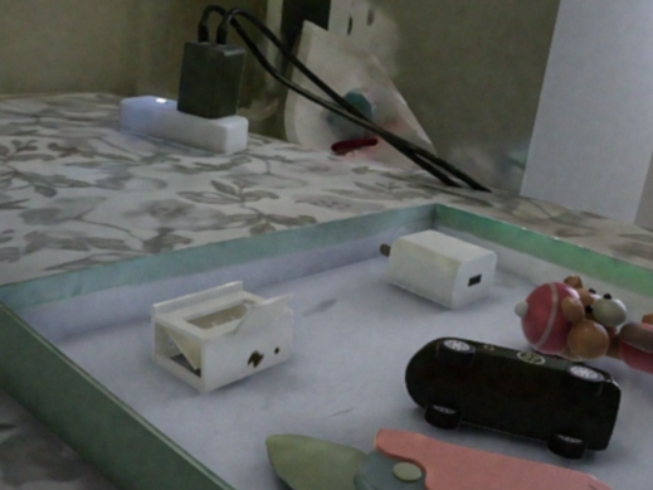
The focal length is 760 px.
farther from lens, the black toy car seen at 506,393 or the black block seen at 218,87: the black block
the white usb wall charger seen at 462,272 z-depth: 15.2 inches
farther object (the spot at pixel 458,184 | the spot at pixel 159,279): the spot at pixel 458,184
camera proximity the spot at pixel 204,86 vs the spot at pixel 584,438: the spot at pixel 584,438
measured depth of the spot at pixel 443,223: 19.2 inches
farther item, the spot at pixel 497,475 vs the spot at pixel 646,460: the spot at pixel 646,460
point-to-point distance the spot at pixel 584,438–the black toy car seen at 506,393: 1.2 inches
